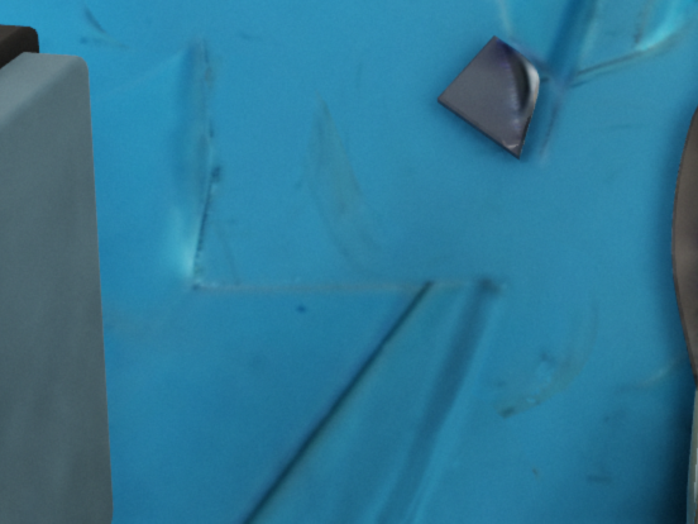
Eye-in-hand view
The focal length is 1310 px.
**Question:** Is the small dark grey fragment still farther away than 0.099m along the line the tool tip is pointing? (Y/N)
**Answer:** N.

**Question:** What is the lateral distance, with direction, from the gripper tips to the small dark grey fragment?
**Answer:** Left by 0.005m.

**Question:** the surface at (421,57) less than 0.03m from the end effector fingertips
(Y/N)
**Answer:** N.

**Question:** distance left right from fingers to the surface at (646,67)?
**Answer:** Right by 0.012m.

